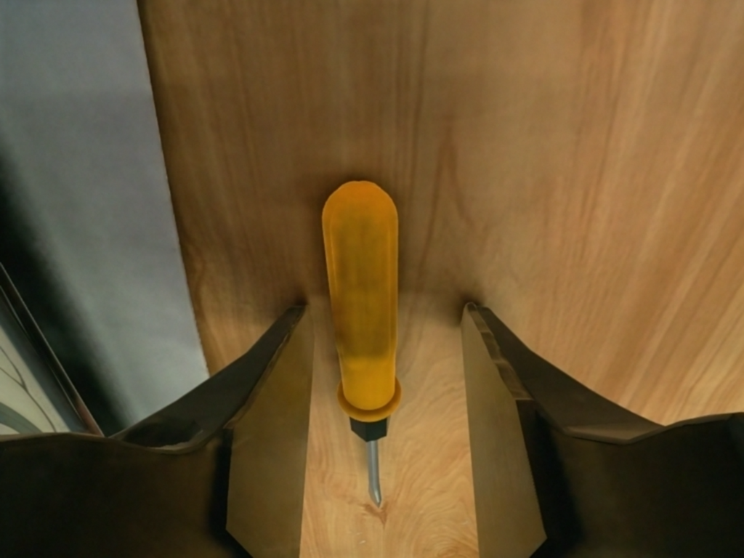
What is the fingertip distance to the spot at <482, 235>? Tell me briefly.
Estimated at 1.3 in.
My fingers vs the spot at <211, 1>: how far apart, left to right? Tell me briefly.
Roughly 1.3 in left for the spot at <211, 1>.
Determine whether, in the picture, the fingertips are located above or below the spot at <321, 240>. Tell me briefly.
The fingertips appear below the spot at <321, 240> in the picture.
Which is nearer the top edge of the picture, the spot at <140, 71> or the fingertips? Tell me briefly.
The spot at <140, 71> is nearer the top of the picture than the fingertips.
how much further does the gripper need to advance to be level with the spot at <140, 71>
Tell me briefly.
0.3 in along the approach axis.
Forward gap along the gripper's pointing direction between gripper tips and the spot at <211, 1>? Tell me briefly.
0.6 in or so.
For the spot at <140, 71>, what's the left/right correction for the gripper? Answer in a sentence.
It's 1.8 in left.
